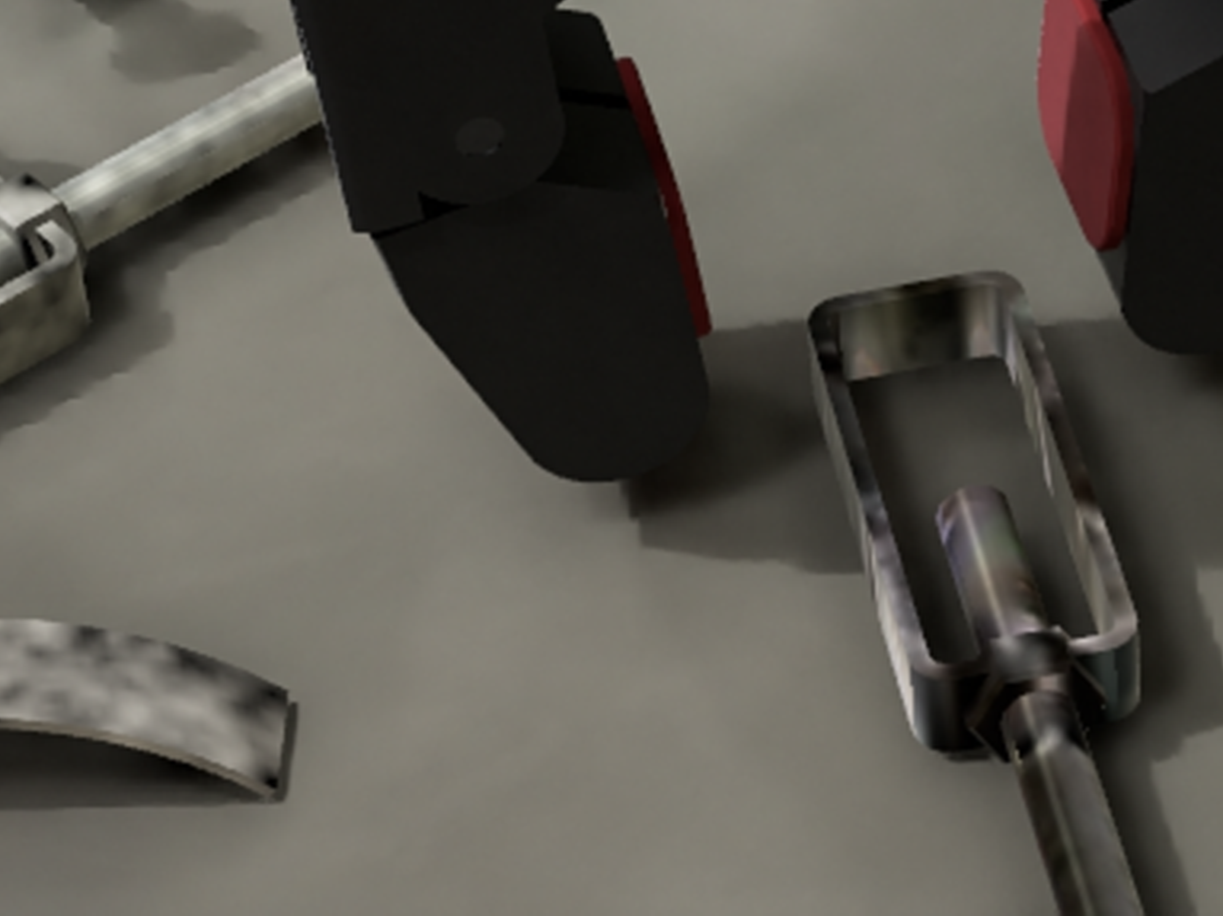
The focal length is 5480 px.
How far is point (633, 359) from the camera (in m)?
0.70
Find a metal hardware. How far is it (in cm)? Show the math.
Position in the image: (1036, 703)
Edge pixels: (884, 636), (1120, 566)
Apparent span = sqrt((1120 - 884)^2 + (636 - 566)^2) = 246 px
Physical span ≈ 3.1 cm
Depth = focal length * physical span / apparent span = 5480 * 3.1 / 246 = 69.1 cm
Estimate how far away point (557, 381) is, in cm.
69.8
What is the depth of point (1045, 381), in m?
0.72
